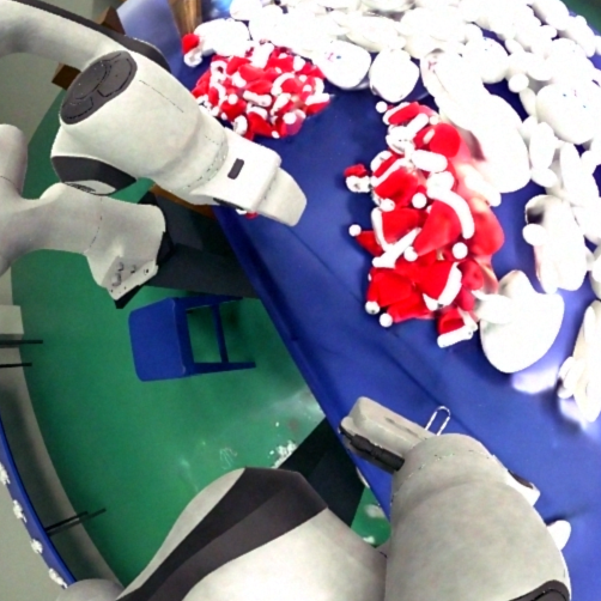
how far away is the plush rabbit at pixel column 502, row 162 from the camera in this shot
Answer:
About 10.2 in
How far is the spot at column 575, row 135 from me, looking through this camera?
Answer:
About 8.0 in
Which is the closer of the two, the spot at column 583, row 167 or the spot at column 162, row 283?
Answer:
The spot at column 583, row 167
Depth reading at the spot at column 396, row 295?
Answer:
About 13.8 in
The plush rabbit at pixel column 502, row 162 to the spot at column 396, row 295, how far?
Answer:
About 8.3 in
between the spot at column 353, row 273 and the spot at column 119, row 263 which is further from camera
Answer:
The spot at column 119, row 263
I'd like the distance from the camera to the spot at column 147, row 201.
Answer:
About 21.2 in
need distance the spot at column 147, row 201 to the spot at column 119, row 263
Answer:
About 6.2 in
